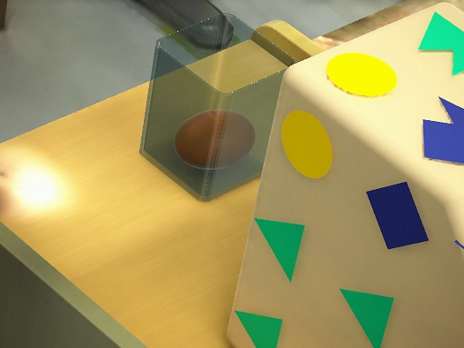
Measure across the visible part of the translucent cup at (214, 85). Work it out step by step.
Actual span ≈ 10.1 cm
Edge pixels: (183, 188), (236, 17)
Span in the image = √((236 − 183)² + (188 − 17)²) = 179 px
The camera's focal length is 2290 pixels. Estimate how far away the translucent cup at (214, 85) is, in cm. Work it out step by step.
Distance from the camera = focal length × actual span / span in the image = 2290 × 10.1 / 179 = 129.2 cm
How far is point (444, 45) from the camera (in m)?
1.12
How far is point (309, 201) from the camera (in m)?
1.10
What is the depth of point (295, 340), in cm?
114.6
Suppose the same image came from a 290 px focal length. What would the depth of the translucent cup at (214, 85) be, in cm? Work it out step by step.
Distance from the camera = focal length × actual span / span in the image = 290 × 10.1 / 179 = 16.4 cm
